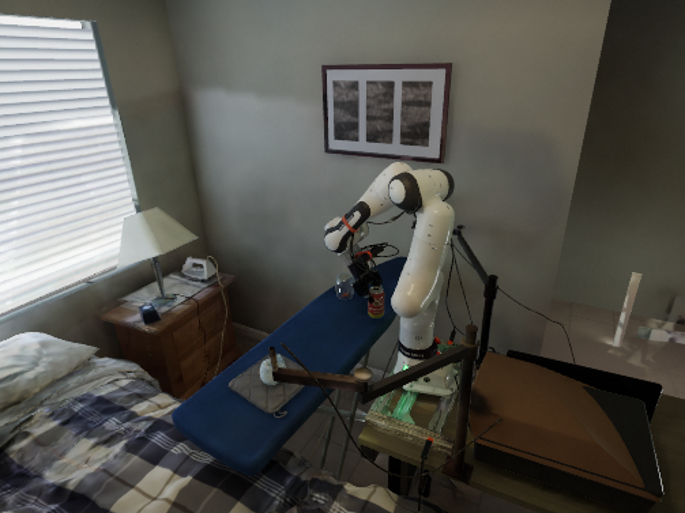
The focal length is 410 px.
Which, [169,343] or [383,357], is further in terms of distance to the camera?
[383,357]

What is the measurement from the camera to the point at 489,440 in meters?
1.095

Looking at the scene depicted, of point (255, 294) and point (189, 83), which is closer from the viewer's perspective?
point (189, 83)

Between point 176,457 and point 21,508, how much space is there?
0.422m

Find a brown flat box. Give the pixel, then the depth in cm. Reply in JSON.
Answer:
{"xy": [582, 425], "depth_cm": 104.8}

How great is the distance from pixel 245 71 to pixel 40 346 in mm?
1637

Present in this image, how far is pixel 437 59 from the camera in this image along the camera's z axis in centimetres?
175.6

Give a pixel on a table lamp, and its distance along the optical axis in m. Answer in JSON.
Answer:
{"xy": [146, 238], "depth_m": 2.056}

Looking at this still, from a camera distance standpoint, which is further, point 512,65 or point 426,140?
point 426,140

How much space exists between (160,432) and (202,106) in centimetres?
187.0

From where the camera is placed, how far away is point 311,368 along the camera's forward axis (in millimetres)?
1448

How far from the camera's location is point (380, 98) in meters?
1.936

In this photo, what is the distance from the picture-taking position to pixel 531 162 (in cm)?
173.1

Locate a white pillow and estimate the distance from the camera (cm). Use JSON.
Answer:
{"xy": [21, 357], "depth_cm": 164.6}

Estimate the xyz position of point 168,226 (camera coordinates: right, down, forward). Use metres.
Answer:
(-0.899, -0.156, 2.162)

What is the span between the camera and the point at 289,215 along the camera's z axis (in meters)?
2.502

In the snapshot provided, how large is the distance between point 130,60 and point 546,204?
2241 millimetres

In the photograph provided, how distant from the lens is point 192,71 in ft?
8.014

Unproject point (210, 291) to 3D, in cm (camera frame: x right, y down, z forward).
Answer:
(-76.6, 20.6, 243.8)

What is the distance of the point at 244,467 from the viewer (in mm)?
1131
